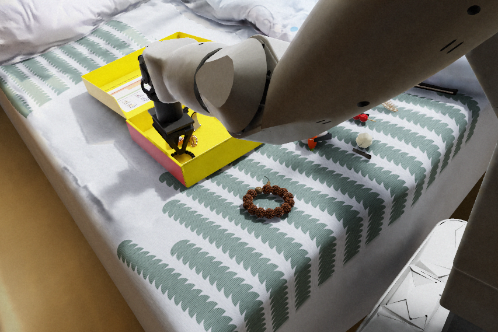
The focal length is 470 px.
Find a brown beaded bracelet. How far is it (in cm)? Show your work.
Location: (248, 198)
Opposite edges: (249, 189), (286, 213)
Size in the image = √((286 - 249)² + (213 - 189)²) = 44 px
True size ≈ 9.2 cm
Distance = focal length · true size / size in the image = 470 · 9.2 / 44 = 98.3 cm
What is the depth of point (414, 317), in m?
0.931
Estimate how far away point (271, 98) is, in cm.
45.4
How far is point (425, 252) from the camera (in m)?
1.034
